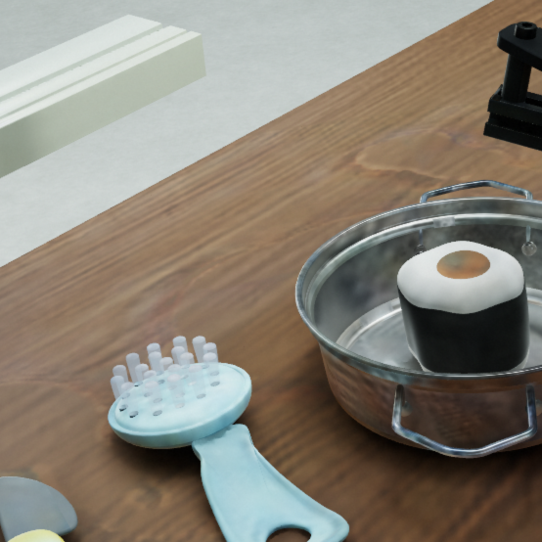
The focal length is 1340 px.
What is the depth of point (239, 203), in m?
0.511
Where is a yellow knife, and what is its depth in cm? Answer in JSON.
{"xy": [33, 512], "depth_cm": 35.3}
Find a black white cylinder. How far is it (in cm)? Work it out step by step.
Position in the image: (469, 327)
Edges: (402, 315), (527, 301)
Apparent size = √((527 − 402)² + (315 − 301)²) = 126 px
Actual size ≈ 3.6 cm
Distance from the camera = focal length × actual size / apparent size = 1340 × 3.6 / 126 = 38.3 cm
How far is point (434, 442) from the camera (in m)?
0.329
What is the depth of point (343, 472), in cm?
36.7
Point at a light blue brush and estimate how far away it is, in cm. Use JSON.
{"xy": [257, 488], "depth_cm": 35.8}
